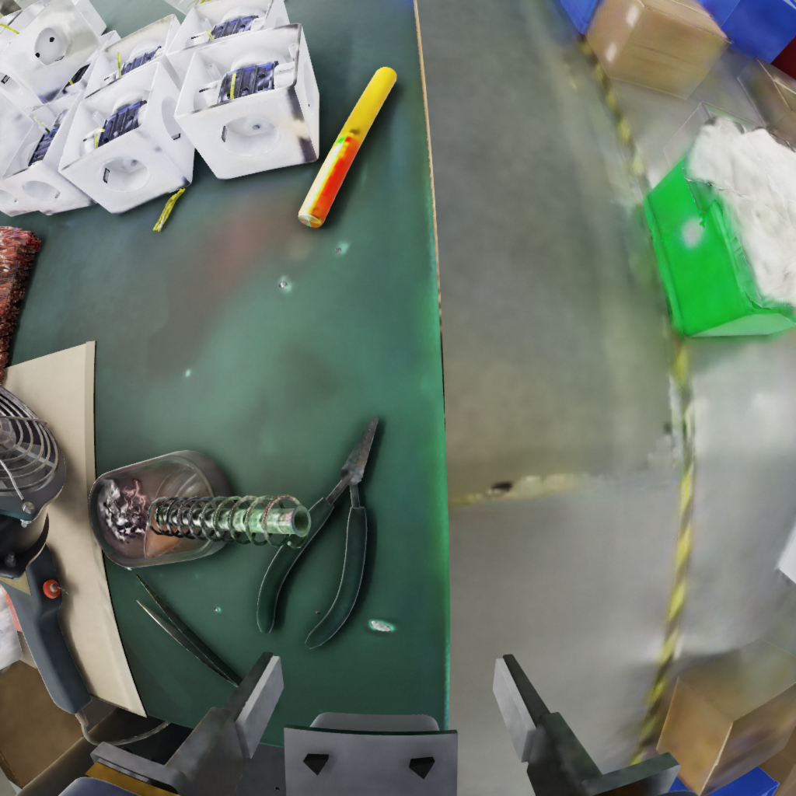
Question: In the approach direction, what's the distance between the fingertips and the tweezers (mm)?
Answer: 77 mm

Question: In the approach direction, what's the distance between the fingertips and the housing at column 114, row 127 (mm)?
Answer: 27 mm

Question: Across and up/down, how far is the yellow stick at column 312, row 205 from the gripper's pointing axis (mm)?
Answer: left 47 mm and up 238 mm

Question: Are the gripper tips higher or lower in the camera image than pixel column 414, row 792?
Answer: higher

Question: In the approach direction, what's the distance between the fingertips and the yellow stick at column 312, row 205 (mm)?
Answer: 65 mm

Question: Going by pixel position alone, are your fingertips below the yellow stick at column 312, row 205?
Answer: yes

